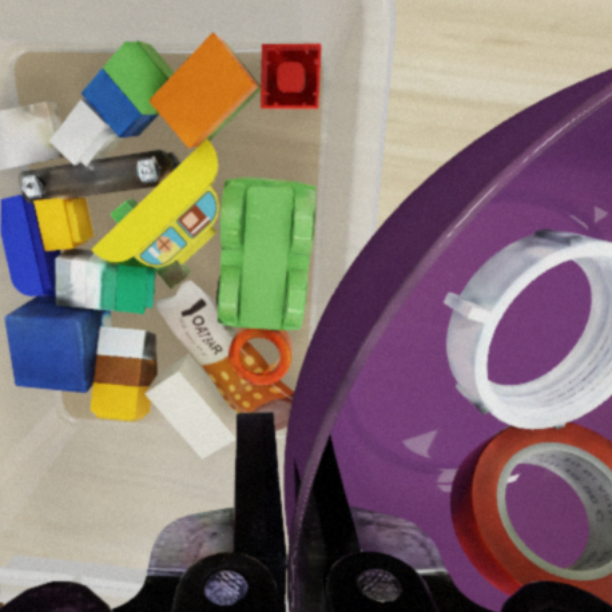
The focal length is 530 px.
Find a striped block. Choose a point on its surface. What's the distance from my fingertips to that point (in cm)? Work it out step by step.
Where the fingertips would meet: at (279, 455), depth ≈ 10.7 cm
Striped block: at (127, 380), depth ≈ 35.6 cm
Forward = object depth - fingertip depth = 35.6 - 10.7 = 24.9 cm
Right of the fingertips ≈ -8.8 cm
Down from the fingertips ≈ 0.6 cm
Total distance = sqrt(forward^2 + right^2 + down^2) = sqrt(24.9^2 + (-8.8)^2 + 0.6^2) = 26.4 cm
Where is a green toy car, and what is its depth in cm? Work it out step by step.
Position in the image: (258, 235)
Edge pixels: (259, 328), (270, 179)
Span in pixels = sqrt((270 - 259)^2 + (328 - 179)^2) = 149 px
Physical span ≈ 9.4 cm
Depth = focal length * physical span / span in pixels = 530 * 9.4 / 149 = 33.4 cm
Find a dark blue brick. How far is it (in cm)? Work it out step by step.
Position in the image: (16, 235)
Edge pixels: (20, 195), (42, 296)
Span in pixels = sqrt((42 - 20)^2 + (296 - 195)^2) = 103 px
Physical span ≈ 6.5 cm
Depth = focal length * physical span / span in pixels = 530 * 6.5 / 103 = 33.4 cm
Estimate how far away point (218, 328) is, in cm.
36.4
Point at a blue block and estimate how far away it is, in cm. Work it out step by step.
Position in the image: (43, 354)
Edge pixels: (8, 339), (97, 347)
Span in pixels = sqrt((97 - 8)^2 + (347 - 339)^2) = 89 px
Physical span ≈ 5.6 cm
Depth = focal length * physical span / span in pixels = 530 * 5.6 / 89 = 33.3 cm
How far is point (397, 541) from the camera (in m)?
0.07
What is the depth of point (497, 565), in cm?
13.9
